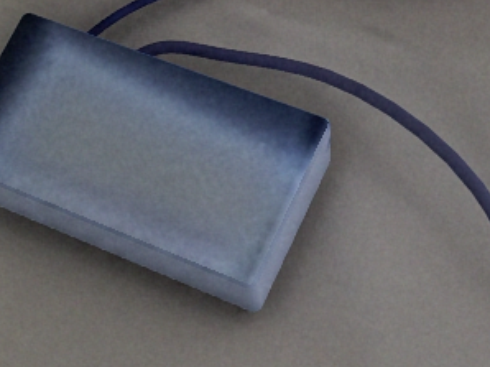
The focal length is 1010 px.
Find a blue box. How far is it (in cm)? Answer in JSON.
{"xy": [231, 168], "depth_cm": 30.1}
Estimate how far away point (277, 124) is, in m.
0.303
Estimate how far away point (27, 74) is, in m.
0.321
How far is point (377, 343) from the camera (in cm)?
30.9
